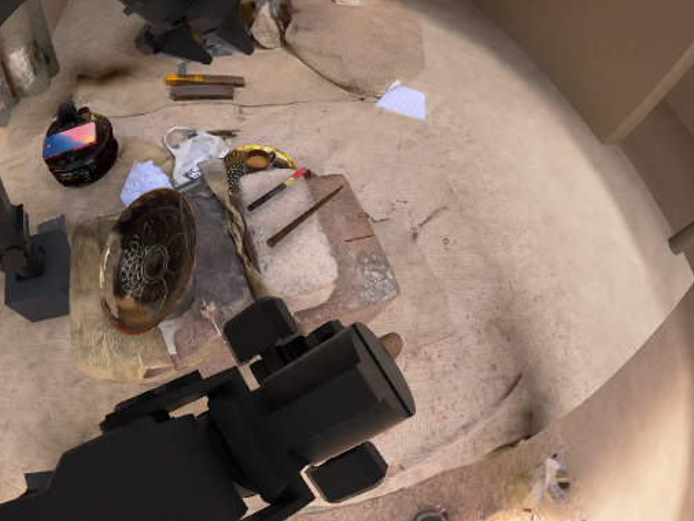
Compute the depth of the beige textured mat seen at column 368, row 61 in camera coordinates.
127.6 centimetres
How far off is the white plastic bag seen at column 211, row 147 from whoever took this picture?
90.2 centimetres
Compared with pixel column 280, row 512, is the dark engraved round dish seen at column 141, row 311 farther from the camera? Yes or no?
yes
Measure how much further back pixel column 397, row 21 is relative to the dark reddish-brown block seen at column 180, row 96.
52.9 centimetres
